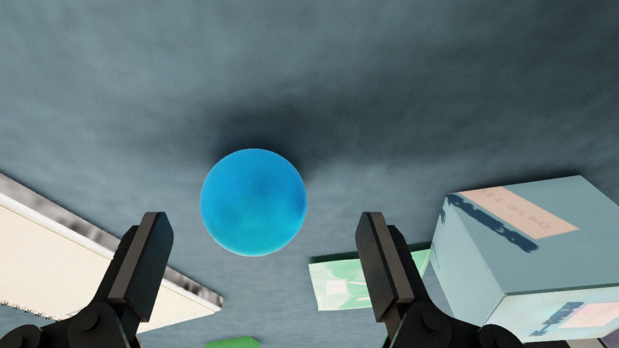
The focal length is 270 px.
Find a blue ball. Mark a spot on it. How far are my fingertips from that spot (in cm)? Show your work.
Where the fingertips would meet: at (264, 213), depth ≈ 12.6 cm
Blue ball: at (263, 198), depth ≈ 10.6 cm
Ahead = object depth − fingertip depth = 10.6 − 12.6 = -2.0 cm
Right of the fingertips ≈ 0.0 cm
Down from the fingertips ≈ -0.9 cm
Distance = √(ahead² + right² + down²) = √((-2.0)² + 0.0² + (-0.9)²) = 2.2 cm
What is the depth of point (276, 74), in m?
0.115
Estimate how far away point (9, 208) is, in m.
0.156
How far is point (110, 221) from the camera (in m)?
0.181
